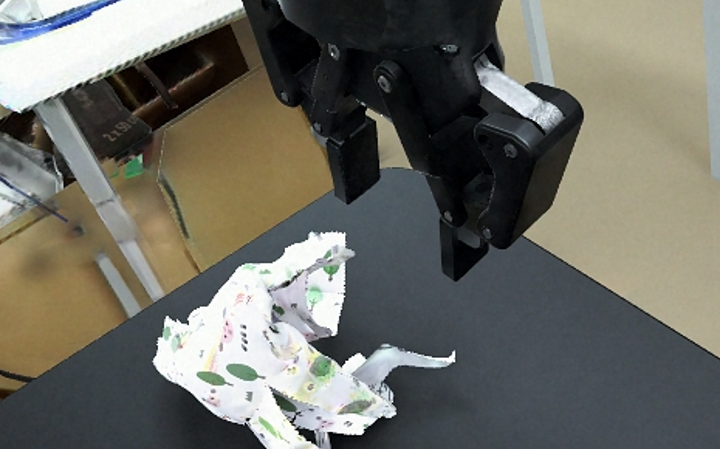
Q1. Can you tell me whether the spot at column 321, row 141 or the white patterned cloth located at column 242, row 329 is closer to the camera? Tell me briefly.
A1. The spot at column 321, row 141 is closer.

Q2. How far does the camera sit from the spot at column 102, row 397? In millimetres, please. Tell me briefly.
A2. 672 millimetres.

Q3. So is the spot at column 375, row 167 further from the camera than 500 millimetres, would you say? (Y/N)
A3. N

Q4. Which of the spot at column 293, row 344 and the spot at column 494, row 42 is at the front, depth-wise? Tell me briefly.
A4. That would be the spot at column 494, row 42.

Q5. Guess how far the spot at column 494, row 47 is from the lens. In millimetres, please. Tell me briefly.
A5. Around 288 millimetres.

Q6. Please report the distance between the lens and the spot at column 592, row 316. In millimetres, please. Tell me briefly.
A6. About 601 millimetres.

